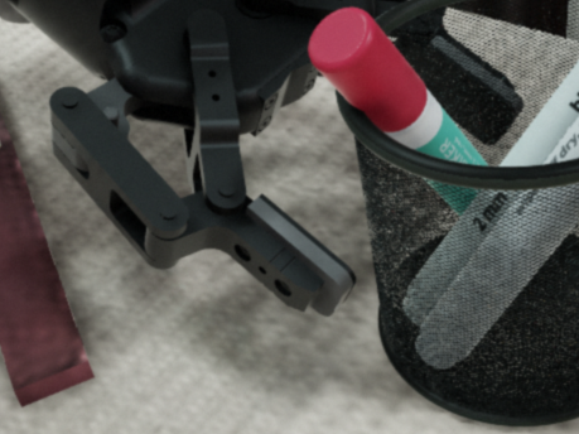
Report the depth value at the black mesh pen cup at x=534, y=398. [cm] The distance between the lens and the black mesh pen cup at x=534, y=398 is 28.3 cm.
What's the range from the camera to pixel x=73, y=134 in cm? Pixel x=73, y=134 has a depth from the camera of 26.9 cm.
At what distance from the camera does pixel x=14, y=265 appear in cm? The depth of pixel x=14, y=265 is 34.7 cm.
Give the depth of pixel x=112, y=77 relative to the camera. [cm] In this image, the depth of pixel x=112, y=77 is roughly 30.0 cm.
